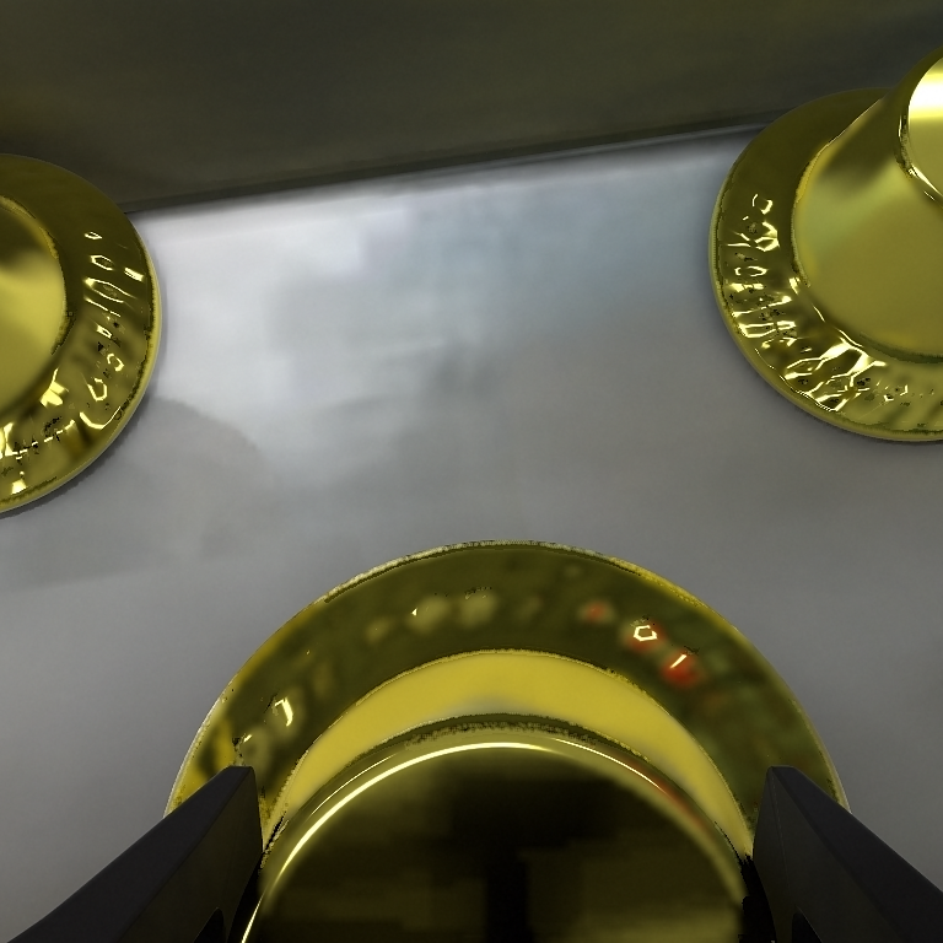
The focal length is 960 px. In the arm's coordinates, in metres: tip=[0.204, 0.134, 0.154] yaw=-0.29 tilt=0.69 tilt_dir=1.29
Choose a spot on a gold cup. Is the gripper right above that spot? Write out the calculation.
Gold cup: at (862, 222)
Spot straight below the gripper: (508, 749)
Offset right in the image ≈ 0.078 m
Offset up in the image ≈ 0.120 m
Image right, in the arm's axes = (cos(yaw), sin(yaw)) = (cos(-0.29), sin(-0.29)) = (0.958, -0.286)
Image up, in the arm's axes = (-sin(yaw), cos(yaw)) = (0.286, 0.958)
Move = offset right × image right + offset up × image up = 0.078 × (0.958, -0.286) + 0.120 × (0.286, 0.958) = (0.109, 0.093) m
Goal = tip + move = (0.204, 0.134) + (0.109, 0.093) = (0.313, 0.227) m
Distance to move = √(0.109² + 0.093²) = 0.143 m
Lined up (within 0.02 m)? 0.143 ≥ 0.02, so no
